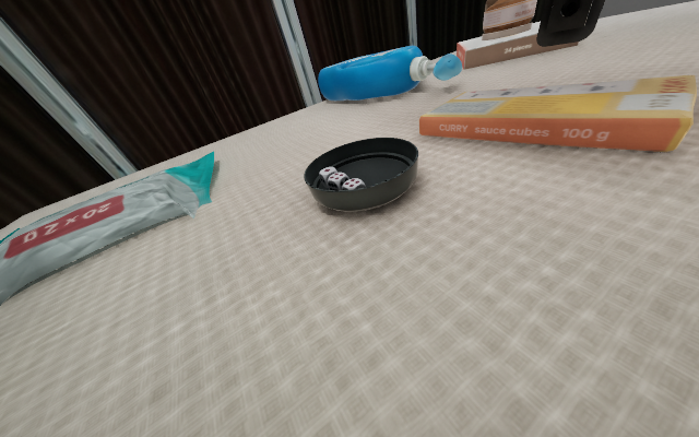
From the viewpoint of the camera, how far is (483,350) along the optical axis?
0.231 feet

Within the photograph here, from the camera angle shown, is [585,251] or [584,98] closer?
[585,251]

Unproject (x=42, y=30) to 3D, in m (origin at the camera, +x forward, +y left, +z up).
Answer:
(0.423, 0.584, 0.358)

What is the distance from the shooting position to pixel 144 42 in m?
0.490

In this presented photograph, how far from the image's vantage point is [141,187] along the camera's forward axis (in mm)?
209

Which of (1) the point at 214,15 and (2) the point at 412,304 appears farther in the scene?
(1) the point at 214,15

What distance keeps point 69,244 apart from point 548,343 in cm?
30.1

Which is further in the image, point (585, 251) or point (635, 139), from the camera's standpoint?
point (635, 139)

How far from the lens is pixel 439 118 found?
0.195 m

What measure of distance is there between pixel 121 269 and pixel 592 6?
0.306 m

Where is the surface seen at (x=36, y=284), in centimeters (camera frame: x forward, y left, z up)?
(16.6, 23.3, -4.9)

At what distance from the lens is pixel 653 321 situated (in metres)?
0.066

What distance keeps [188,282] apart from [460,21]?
118.9 centimetres

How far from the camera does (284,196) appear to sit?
18.5 centimetres

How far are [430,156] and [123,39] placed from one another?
0.706 meters

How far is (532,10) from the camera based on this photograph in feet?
1.308

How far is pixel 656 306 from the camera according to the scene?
0.226 ft

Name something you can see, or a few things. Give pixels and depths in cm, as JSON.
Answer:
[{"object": "black dish", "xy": [388, 163], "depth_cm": 17.8}, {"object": "blue pump bottle", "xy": [353, 74], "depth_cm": 37.1}]
